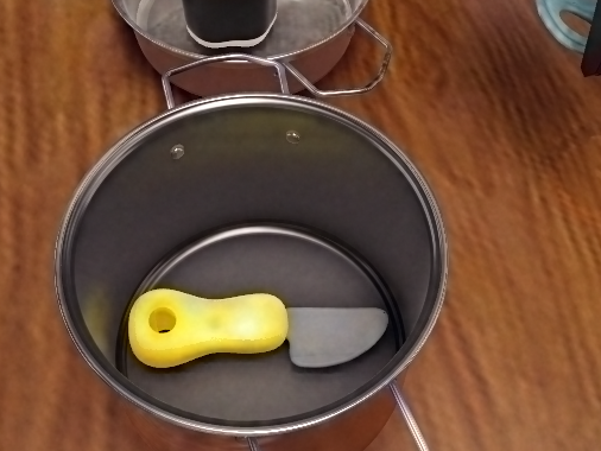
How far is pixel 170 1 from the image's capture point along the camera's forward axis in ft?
1.075

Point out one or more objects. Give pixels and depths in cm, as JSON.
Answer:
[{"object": "yellow knife", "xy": [252, 328], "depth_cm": 23.5}]

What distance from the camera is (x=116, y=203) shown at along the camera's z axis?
216 millimetres

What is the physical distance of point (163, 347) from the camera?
228 millimetres

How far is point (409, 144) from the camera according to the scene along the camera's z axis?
293 mm

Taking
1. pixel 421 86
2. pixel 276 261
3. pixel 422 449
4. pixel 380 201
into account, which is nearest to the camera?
pixel 422 449

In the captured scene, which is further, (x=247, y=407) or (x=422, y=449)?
(x=247, y=407)

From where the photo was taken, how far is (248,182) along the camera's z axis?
249 mm

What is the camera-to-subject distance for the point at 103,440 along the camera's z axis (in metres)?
0.234

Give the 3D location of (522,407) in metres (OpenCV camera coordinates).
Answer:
(0.069, 0.056, 0.241)

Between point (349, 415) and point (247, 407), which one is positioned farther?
point (247, 407)

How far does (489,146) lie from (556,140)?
0.026 metres

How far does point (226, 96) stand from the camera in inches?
8.49

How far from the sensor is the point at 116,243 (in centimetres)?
22.7

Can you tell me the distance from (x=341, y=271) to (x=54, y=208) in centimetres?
10.3

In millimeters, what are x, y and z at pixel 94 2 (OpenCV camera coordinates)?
(-86, -93, 329)

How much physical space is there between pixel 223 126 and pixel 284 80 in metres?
0.024

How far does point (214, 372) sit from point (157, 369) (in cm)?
1.8
